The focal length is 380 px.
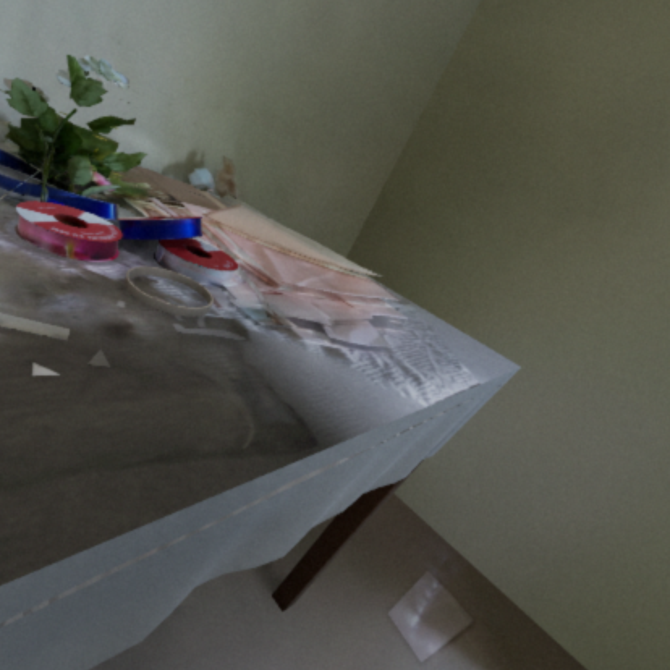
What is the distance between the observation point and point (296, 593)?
31.85 inches

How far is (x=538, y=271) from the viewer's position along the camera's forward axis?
4.304 ft

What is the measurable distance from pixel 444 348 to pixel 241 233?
31.8 cm

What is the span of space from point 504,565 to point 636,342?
2.459ft

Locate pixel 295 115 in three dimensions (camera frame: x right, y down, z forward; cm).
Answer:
(-14.3, -51.8, 102.5)

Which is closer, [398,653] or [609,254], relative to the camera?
[398,653]

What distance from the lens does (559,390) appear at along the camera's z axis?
128.6 cm

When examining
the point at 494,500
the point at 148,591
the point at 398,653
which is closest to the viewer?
the point at 148,591

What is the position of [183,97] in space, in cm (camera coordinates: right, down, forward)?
(-32.6, -45.8, 76.2)

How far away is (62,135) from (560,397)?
4.362 feet

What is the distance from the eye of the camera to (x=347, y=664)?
2.696 ft

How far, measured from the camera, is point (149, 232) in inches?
13.95

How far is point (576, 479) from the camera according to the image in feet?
4.148

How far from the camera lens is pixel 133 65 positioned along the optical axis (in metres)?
0.659

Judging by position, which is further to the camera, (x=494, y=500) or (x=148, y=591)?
(x=494, y=500)

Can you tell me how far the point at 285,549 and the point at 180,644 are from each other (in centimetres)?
57.4

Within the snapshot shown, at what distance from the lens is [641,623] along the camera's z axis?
119.8cm

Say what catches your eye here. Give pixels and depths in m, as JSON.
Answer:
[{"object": "square paper sheet", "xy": [436, 622], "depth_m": 1.075}]
